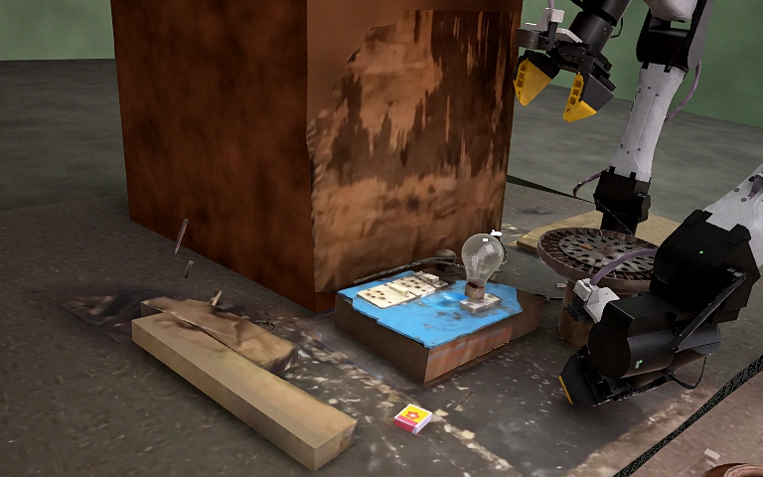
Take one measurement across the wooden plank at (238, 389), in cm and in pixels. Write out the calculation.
Physical size ~ 6.3 cm
Opposite edges: (227, 409), (254, 362)
Size in pixels = sqrt((254 - 227)**2 + (409 - 362)**2) = 54 px
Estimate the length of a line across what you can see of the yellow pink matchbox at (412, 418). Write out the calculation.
Physical size ~ 3.2 cm
Opposite edges: (399, 413), (426, 424)
Size in pixels = sqrt((426 - 399)**2 + (424 - 413)**2) = 29 px
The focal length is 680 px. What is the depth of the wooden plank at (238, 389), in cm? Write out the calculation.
Distance = focal length * physical size / size in pixels = 680 * 6.3 / 54 = 79.3 cm
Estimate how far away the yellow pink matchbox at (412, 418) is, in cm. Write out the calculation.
Distance = focal length * physical size / size in pixels = 680 * 3.2 / 29 = 75.0 cm
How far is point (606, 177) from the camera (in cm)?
119.7
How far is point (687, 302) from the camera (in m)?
0.669
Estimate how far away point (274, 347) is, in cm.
82.8
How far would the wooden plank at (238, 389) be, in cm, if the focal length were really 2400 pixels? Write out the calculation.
Distance = focal length * physical size / size in pixels = 2400 * 6.3 / 54 = 280.0 cm
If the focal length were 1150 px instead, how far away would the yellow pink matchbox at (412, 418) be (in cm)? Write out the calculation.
Distance = focal length * physical size / size in pixels = 1150 * 3.2 / 29 = 126.9 cm
